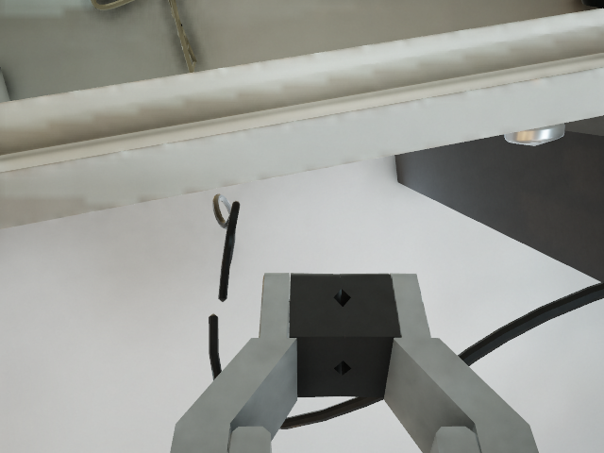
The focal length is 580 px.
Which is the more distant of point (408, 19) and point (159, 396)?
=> Point (159, 396)
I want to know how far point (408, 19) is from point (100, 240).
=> 74 centimetres
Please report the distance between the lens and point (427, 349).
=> 9 centimetres
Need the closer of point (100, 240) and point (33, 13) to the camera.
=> Point (33, 13)
